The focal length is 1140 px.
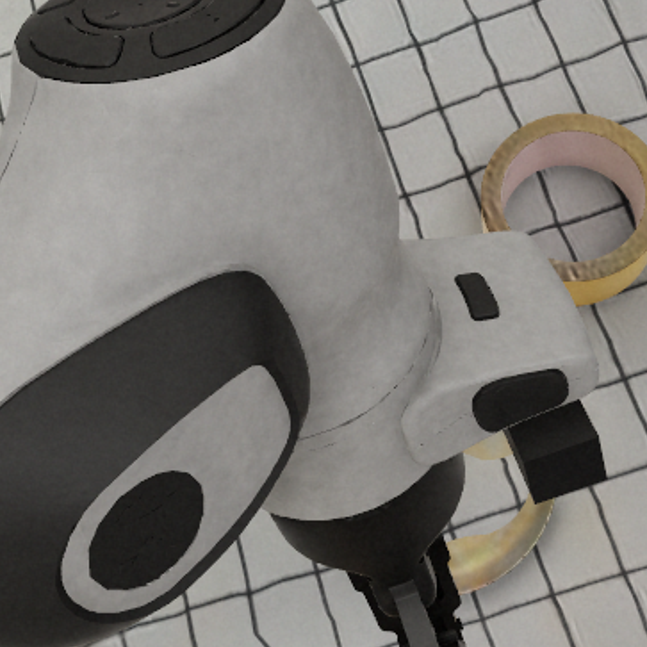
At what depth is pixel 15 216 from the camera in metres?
0.259

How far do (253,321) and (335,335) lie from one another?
0.158 feet

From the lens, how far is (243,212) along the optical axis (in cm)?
27.2

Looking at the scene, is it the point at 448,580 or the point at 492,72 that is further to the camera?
the point at 492,72

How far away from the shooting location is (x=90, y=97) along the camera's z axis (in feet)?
0.830

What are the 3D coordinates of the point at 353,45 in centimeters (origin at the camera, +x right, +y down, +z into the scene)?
(1.9, -17.6, 71.6)

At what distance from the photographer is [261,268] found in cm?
28.4

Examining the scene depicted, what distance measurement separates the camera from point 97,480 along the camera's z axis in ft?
0.817

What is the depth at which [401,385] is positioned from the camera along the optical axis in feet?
1.130

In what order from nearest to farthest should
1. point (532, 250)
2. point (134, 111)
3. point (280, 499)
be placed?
1. point (134, 111)
2. point (280, 499)
3. point (532, 250)

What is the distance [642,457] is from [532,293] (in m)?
0.281

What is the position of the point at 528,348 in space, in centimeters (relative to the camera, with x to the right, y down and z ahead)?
(6.4, 0.7, 36.2)

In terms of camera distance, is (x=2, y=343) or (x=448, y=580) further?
(x=448, y=580)

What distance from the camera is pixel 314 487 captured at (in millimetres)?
359

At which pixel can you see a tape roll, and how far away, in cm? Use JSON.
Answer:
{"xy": [621, 161], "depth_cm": 63.5}

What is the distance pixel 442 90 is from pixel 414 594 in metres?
0.368

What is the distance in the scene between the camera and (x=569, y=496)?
24.76 inches

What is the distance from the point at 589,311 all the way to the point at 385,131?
0.534 feet
